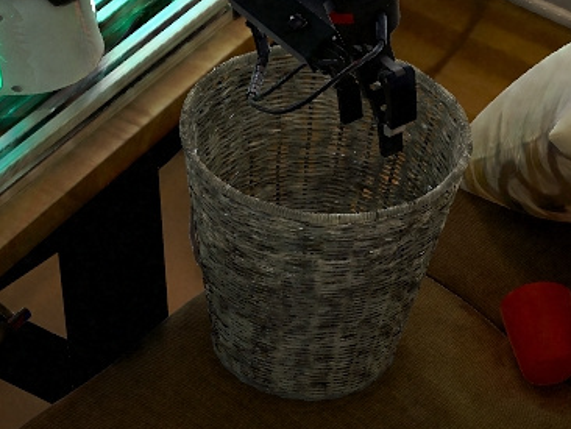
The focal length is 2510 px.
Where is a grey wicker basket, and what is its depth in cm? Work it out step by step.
Pixel: (420, 219)
Opposite edges: (193, 217), (438, 239)
Size in pixels = √((438 − 193)² + (239 − 217)²) = 246 px
Physical size ≈ 23.8 cm
Depth = focal length × physical size ÷ size in pixels = 2510 × 23.8 ÷ 246 = 242.8 cm
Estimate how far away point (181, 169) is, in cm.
359.0
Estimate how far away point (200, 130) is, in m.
2.465
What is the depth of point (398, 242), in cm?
239.7
